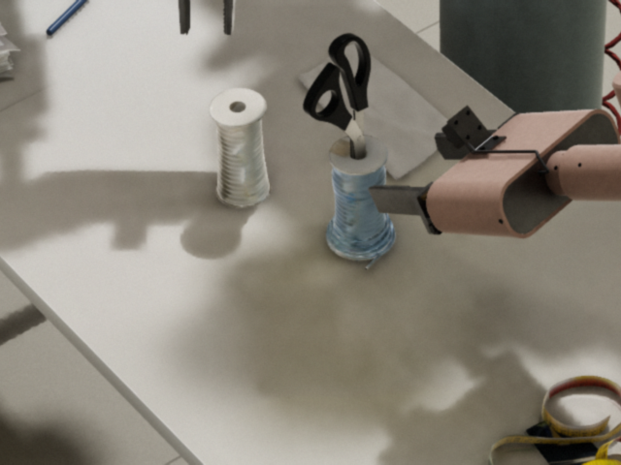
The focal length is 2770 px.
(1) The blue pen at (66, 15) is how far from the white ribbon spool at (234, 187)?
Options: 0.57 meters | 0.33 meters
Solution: 0.33 meters
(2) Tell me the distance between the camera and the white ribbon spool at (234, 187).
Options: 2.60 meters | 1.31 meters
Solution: 2.60 meters
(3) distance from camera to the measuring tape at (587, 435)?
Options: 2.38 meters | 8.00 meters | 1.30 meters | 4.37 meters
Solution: 2.38 meters
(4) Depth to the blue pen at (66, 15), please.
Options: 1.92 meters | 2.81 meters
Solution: 2.81 meters
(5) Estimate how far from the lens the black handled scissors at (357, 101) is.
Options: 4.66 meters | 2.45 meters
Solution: 2.45 meters
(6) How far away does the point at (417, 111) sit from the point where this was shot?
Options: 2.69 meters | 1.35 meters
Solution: 2.69 meters
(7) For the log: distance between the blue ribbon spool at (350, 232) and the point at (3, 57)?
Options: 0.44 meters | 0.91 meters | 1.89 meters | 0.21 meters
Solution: 0.44 meters
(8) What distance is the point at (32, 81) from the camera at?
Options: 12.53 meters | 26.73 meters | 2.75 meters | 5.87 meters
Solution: 2.75 meters
